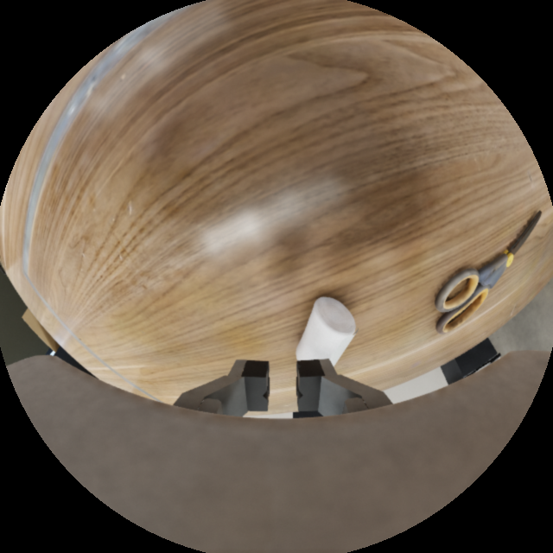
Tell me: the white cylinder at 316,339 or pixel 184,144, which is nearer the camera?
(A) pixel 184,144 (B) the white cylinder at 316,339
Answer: A
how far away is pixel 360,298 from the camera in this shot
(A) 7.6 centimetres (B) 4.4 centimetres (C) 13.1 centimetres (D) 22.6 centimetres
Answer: C
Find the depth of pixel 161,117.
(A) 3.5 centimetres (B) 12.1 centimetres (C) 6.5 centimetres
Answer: C
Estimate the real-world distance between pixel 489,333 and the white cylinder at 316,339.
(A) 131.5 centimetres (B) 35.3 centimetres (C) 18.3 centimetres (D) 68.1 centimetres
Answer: B
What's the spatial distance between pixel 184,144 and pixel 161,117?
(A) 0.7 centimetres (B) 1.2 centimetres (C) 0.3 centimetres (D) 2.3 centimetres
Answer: D
